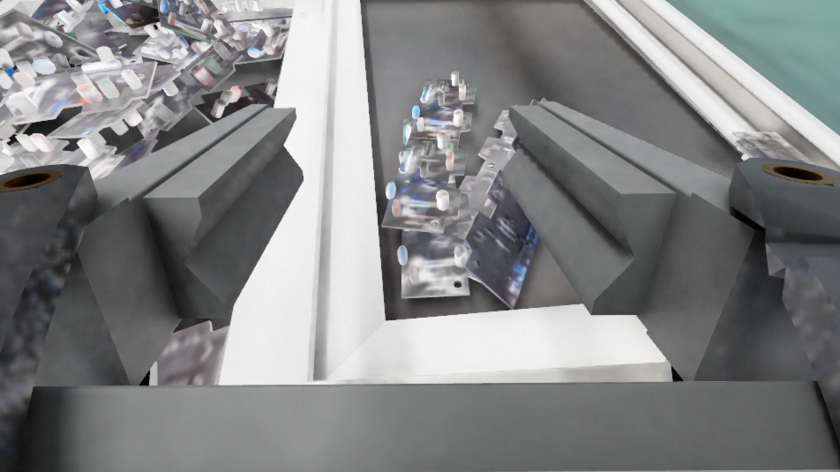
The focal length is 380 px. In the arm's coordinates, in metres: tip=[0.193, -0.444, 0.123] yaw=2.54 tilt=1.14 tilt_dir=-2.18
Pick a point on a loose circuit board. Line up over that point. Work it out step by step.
Loose circuit board: at (132, 85)
Going straight down, the gripper lands at: (397, 308)
Gap right in the picture ≈ -0.146 m
Gap up in the picture ≈ 0.098 m
Picture right, in the arm's axes = (cos(yaw), sin(yaw)) = (cos(2.54), sin(2.54)) = (-0.824, 0.566)
Picture up, in the arm's axes = (-sin(yaw), cos(yaw)) = (-0.566, -0.824)
Move = gap right * picture right + gap up * picture up = -0.146 * (-0.824, 0.566) + 0.098 * (-0.566, -0.824) = (0.065, -0.163) m
Target = tip + move = (0.193, -0.444) + (0.065, -0.163) = (0.258, -0.607) m
Length of the move = sqrt(0.065^2 + (-0.163)^2) = 0.175 m
Already lined up (within 0.02 m)? 0.175 >= 0.02, so no
